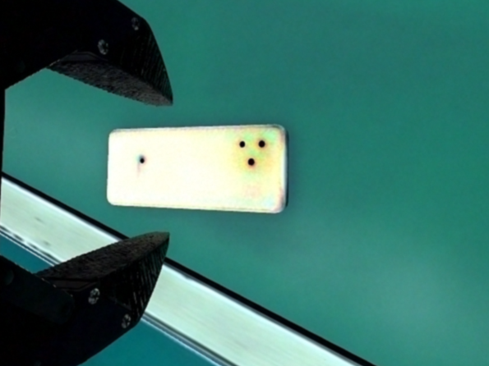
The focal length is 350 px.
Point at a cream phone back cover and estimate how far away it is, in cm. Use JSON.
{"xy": [212, 162], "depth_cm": 20.6}
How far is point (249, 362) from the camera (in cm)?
20.0
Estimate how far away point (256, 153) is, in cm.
19.8
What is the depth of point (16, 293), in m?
0.088
